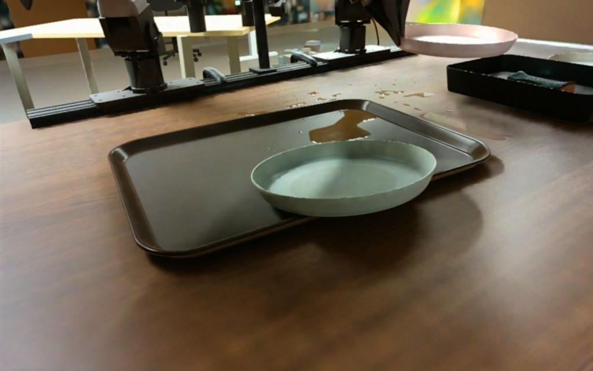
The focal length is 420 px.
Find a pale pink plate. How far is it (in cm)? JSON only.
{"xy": [462, 37], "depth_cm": 71.1}
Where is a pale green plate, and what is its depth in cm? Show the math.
Pixel: (335, 174)
Endpoints: (253, 185), (434, 171)
Apparent size = sqrt((434 - 253)^2 + (185 - 171)^2) = 182 px
True size: about 18.1 cm
Depth = focal length * true size / apparent size = 420 * 18.1 / 182 = 41.8 cm
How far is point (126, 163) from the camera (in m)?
0.536
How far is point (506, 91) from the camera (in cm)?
67.5
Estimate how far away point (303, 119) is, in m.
0.660
